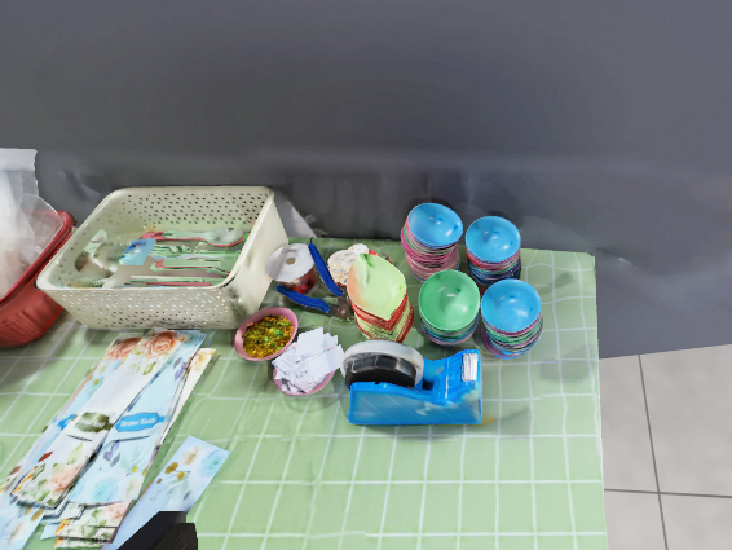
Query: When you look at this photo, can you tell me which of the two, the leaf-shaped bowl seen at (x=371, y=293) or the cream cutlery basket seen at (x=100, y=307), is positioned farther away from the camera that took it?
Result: The cream cutlery basket.
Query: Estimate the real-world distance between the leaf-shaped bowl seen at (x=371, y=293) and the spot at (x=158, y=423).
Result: Approximately 28.0 cm.
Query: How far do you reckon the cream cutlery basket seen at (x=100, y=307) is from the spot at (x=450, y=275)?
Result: Approximately 46.9 cm.
